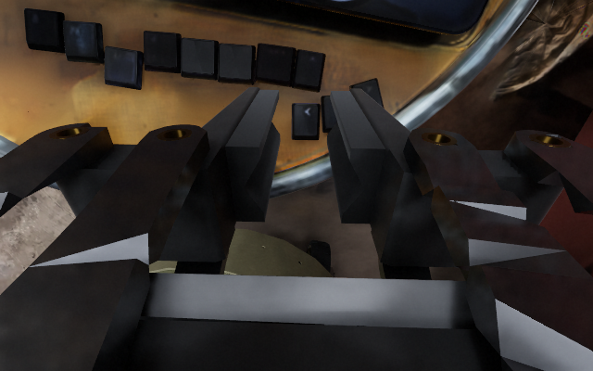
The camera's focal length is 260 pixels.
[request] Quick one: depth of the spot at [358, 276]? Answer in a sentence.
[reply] I'd estimate 72.8 centimetres.
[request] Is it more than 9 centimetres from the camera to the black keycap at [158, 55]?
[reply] yes
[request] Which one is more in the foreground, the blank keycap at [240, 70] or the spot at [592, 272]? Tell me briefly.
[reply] the blank keycap at [240, 70]
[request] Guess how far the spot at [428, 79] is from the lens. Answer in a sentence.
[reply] The depth is 12.6 centimetres.
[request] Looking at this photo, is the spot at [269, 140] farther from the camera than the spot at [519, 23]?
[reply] no
